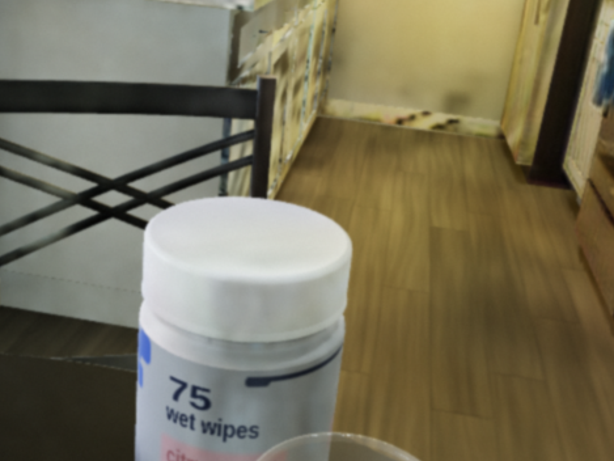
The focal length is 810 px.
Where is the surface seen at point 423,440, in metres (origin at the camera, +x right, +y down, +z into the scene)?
(0.267, 0.482, 1.852)

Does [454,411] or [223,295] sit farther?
[454,411]

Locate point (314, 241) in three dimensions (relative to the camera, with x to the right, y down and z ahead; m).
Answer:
(0.004, 0.006, 0.409)

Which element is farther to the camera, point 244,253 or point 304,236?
point 304,236

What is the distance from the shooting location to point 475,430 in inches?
75.29

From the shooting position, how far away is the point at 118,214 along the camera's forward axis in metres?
1.141

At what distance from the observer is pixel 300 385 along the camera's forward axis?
1.294ft

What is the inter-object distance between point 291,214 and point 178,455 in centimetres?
13.9

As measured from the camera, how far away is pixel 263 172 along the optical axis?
1144 mm

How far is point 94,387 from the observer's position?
2.048ft

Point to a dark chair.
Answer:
(121,97)

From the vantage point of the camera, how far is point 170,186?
1144 millimetres

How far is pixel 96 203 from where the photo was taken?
3.700 feet

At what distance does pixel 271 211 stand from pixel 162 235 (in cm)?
6.9

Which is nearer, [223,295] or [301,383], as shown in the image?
[223,295]

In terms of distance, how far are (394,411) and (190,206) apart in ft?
5.243

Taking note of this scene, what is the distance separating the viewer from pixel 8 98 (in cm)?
103.1

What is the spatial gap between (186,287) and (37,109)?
76.4 centimetres
